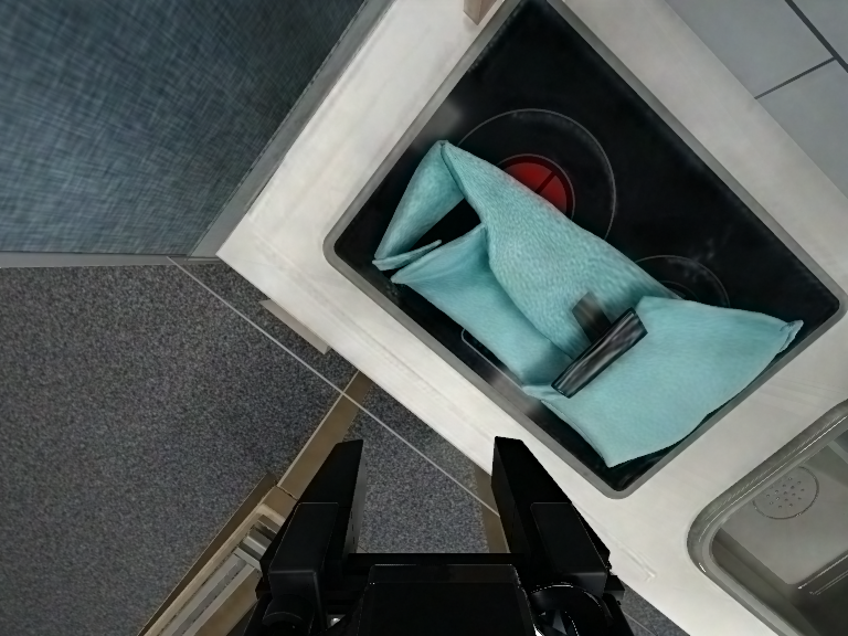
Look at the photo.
(1) Along the line the hand is pointing, how far ahead of the fingertips does the teal cloth near 531,271 lie (m)?
Solution: 0.066m along the approach axis.
(2) vertical offset of the teal cloth near 531,271 from the tool axis in the end effector's frame (m)?
Solution: A correction of 0.076m up.
(3) Which of these is nearer to the robot's fingertips: the spot at pixel 451,412 or the spot at pixel 823,443?
Solution: The spot at pixel 451,412 is nearer.
